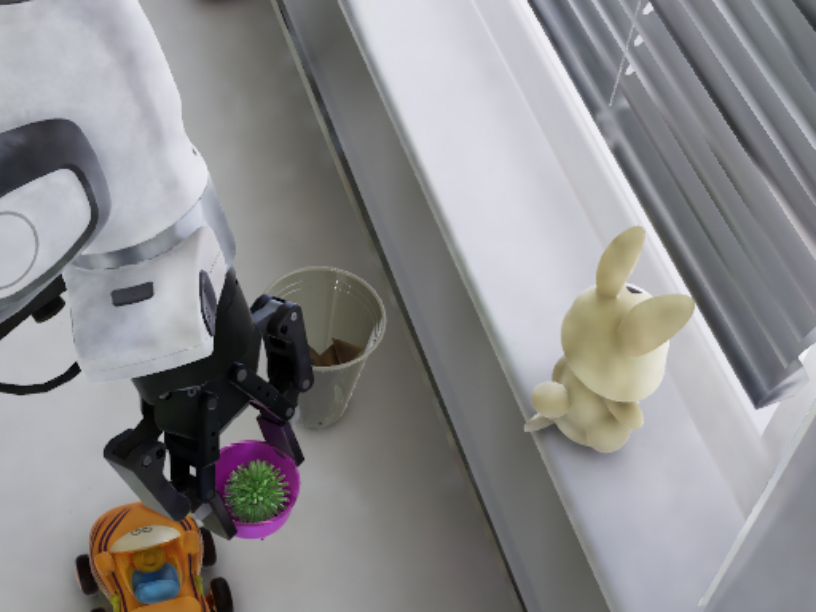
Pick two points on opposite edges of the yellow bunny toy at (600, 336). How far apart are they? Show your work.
Physical size ≈ 5.7 cm
Edge pixels: (562, 319), (664, 365)
Size in the image = √((664 - 562)² + (365 - 319)²) = 112 px
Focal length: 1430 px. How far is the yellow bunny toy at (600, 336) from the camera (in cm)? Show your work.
Depth = focal length · physical size / size in the image = 1430 · 5.7 / 112 = 72.8 cm
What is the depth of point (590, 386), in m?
0.722
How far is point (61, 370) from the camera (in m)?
1.139
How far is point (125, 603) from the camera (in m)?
0.966
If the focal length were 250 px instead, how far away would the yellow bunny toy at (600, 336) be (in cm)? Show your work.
Depth = focal length · physical size / size in the image = 250 · 5.7 / 112 = 12.7 cm
